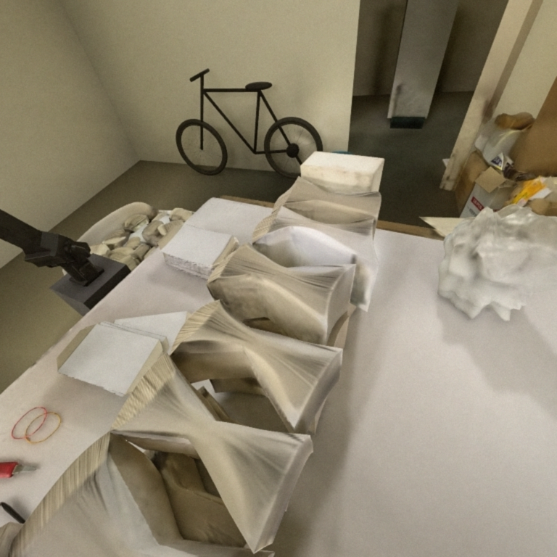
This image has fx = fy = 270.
> Range to the crumpled plastic bag at (477, 266) in millimetres?
468 mm.
> please estimate depth for the point at (274, 413)
Use millimetres.
433 mm.
> What is the distance between the red utility knife at (17, 468) and the crumpled plastic bag at (477, 266), measured point to point in millimetres?
822 mm.
> Is the separation between the red utility knife at (17, 468) and the camera under 730 mm?
Yep.
